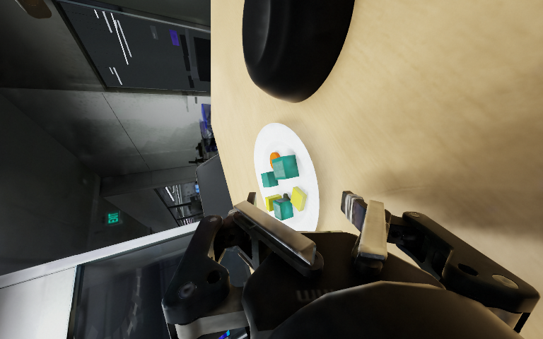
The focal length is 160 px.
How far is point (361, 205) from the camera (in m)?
0.128
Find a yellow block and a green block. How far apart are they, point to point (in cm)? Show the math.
Yellow block: at (297, 196), depth ≈ 26.3 cm
Green block: at (283, 168), depth ≈ 25.6 cm
Difference in the image plane ≈ 5.3 cm
Depth difference = 26.3 − 25.6 = 0.7 cm
Distance = √(difference in the image plane² + depth difference²) = √(5.3² + 0.7²) = 5.3 cm
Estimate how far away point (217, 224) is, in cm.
10.1
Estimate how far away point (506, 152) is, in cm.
9.0
